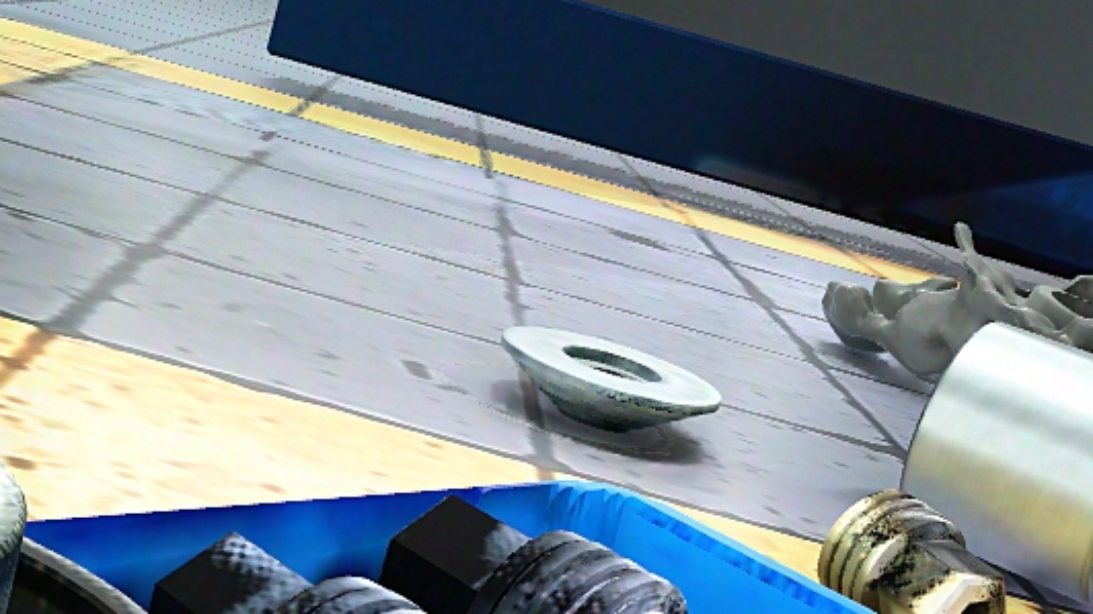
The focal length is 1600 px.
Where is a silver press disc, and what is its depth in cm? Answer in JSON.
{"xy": [596, 389], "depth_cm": 50.9}
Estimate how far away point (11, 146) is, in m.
0.763
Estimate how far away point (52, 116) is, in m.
0.893
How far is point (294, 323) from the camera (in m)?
0.569
